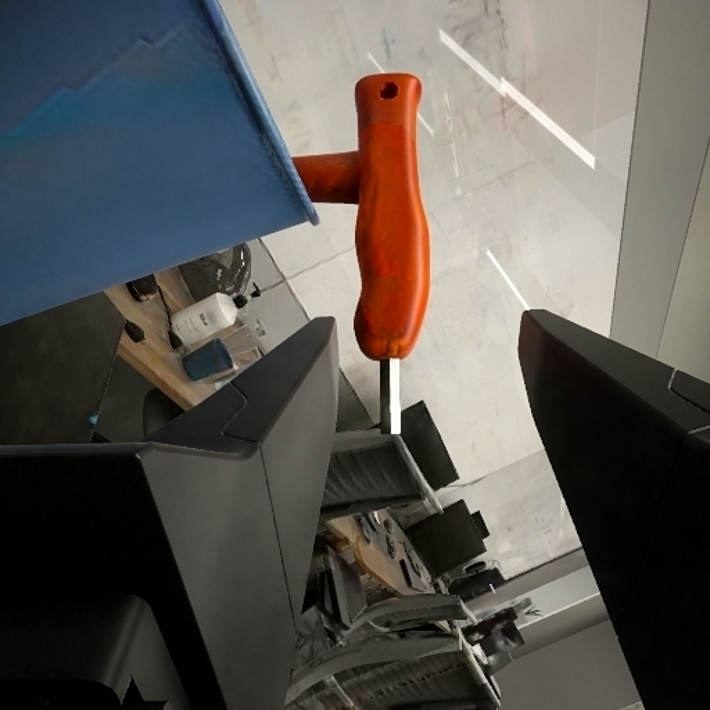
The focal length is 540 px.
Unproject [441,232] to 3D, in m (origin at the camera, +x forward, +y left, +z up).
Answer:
(1.791, -0.287, 0.407)

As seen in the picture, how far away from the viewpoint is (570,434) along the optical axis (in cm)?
8.6

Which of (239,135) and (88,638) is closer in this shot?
(88,638)

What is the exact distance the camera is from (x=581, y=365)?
8.0 centimetres

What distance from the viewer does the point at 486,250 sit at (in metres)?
1.92

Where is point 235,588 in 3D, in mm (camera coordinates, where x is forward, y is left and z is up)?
(55, 12, -24)

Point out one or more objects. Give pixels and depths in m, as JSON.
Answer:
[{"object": "clear cup", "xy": [241, 337], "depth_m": 1.396}, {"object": "pump bottle", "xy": [218, 304], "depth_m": 1.121}]

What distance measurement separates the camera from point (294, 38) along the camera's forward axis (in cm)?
122.4

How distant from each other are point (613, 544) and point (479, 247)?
1908 millimetres

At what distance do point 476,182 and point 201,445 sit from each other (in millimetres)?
1757

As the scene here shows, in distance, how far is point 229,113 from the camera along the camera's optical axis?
11.4 cm

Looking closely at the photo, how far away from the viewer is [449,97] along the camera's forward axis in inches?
56.97

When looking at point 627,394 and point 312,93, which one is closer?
point 627,394

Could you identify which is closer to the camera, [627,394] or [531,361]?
[627,394]

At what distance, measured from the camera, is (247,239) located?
15.1cm

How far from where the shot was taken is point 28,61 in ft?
0.36

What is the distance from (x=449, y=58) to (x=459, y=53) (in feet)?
0.09

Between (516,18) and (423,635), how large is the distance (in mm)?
1606
